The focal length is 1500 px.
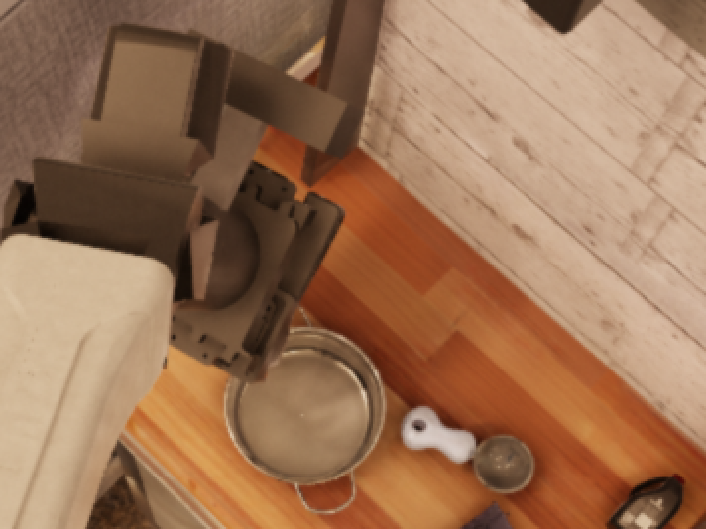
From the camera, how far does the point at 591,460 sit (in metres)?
0.918

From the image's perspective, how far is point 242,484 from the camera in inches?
35.35

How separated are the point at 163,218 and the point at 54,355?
0.087 m

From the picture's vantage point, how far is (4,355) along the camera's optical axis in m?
0.508

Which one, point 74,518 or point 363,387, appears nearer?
point 74,518

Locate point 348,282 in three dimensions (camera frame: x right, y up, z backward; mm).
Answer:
(-3, -11, -946)

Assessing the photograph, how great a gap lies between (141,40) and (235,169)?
10.0 centimetres

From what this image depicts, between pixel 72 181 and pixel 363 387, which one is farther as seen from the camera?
pixel 363 387

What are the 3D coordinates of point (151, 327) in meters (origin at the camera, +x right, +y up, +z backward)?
(-0.073, -0.023, -0.544)

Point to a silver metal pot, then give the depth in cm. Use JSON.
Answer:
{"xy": [310, 399], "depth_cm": 91.7}

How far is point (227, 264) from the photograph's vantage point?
0.701 meters

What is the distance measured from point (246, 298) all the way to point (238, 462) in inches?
7.65

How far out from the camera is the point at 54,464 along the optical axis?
1.563ft

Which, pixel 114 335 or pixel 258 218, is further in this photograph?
pixel 258 218

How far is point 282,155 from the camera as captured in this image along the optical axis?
972 millimetres

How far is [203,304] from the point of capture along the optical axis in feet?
2.333

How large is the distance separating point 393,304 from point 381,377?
0.048 meters

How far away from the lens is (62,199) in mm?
572
